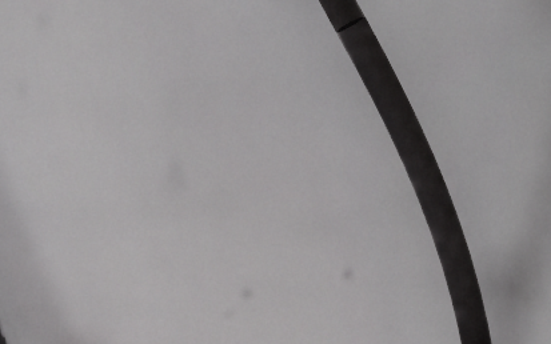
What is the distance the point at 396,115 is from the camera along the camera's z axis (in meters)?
0.096

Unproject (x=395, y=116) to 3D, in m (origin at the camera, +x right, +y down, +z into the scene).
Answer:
(0.011, -0.005, 0.096)

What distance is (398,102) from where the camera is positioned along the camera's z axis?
3.76 inches

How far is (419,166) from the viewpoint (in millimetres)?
97

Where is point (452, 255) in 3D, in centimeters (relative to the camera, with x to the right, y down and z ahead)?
(1.6, 0.8, 9.9)

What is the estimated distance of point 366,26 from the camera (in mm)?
94

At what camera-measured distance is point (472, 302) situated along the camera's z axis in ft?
0.328

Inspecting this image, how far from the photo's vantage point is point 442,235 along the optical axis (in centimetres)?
9.8

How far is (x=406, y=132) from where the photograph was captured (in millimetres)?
96

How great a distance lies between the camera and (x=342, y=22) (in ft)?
0.308

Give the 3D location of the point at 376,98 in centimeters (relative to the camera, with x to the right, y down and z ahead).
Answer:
(0.9, -0.6, 9.6)

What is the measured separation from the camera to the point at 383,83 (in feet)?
0.311
